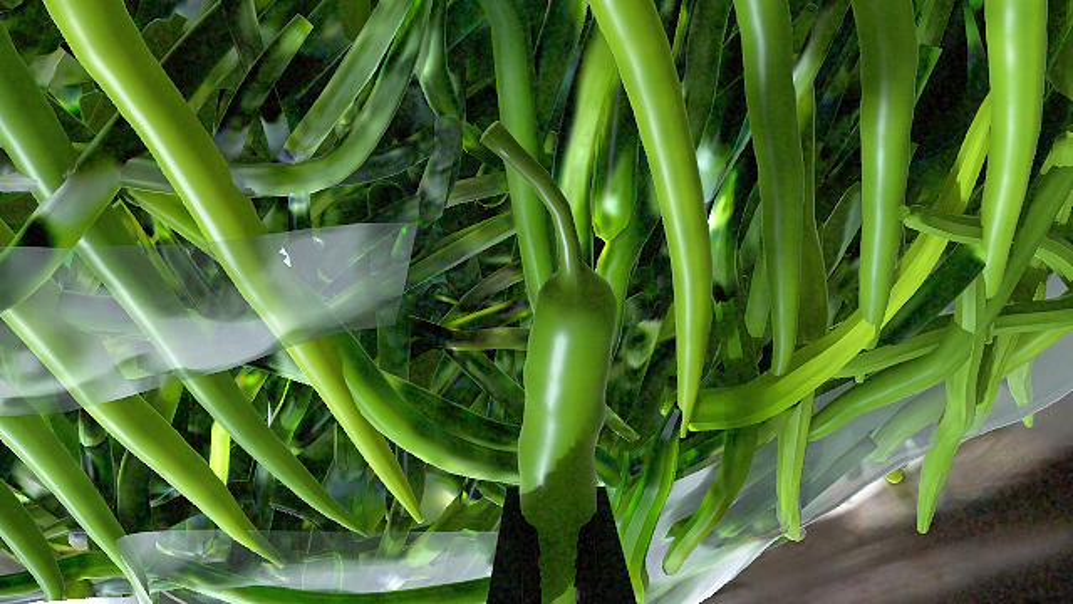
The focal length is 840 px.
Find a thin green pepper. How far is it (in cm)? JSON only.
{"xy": [59, 462], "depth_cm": 23.2}
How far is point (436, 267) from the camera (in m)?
0.232
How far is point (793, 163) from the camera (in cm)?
20.5
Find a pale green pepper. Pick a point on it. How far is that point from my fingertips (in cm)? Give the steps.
Where the fingertips would meet: at (556, 549), depth ≈ 16.9 cm
Pale green pepper: at (210, 202), depth ≈ 18.9 cm
Ahead = object depth - fingertip depth = 18.9 - 16.9 = 2.0 cm
Right of the fingertips ≈ -7.7 cm
Down from the fingertips ≈ -7.2 cm
Straight-line distance = √(ahead² + right² + down²) = √(2.0² + (-7.7)² + (-7.2)²) = 10.7 cm
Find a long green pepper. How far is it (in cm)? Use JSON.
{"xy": [891, 56], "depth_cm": 19.0}
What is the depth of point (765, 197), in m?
0.213
